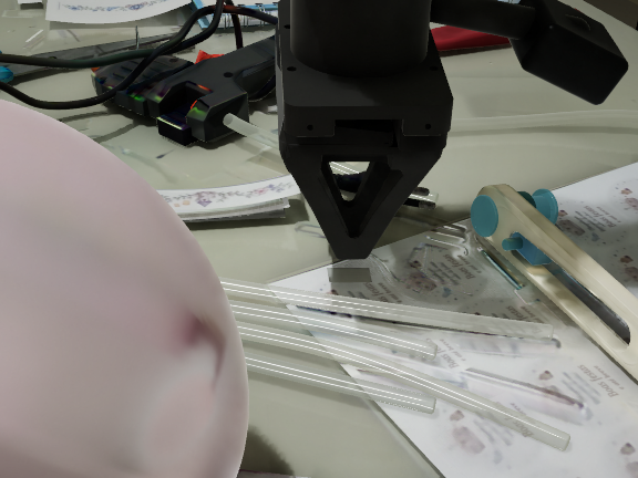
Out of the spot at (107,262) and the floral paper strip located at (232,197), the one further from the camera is the floral paper strip located at (232,197).
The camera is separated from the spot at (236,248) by 526 mm.
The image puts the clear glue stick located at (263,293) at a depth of 482 mm.
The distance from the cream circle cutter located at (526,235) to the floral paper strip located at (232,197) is 151 mm.
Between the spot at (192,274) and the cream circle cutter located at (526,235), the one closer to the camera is the spot at (192,274).
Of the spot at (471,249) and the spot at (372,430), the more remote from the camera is the spot at (471,249).
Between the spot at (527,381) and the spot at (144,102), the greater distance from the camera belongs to the spot at (144,102).
